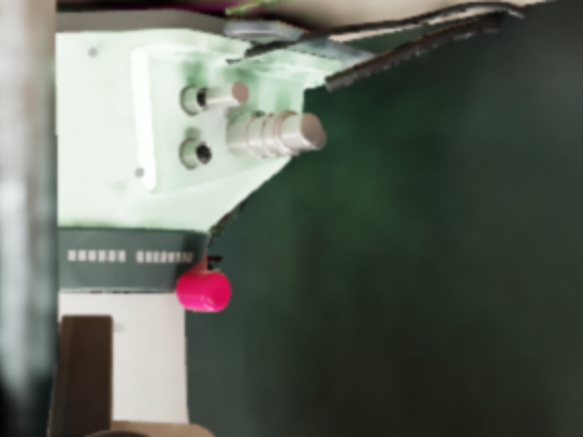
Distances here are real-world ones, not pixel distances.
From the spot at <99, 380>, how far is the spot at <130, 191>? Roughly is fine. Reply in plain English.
Around 20 in.
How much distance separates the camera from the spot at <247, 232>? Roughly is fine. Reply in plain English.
I'd estimate 35 in.
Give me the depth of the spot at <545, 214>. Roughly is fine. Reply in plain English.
It's about 27 in away.
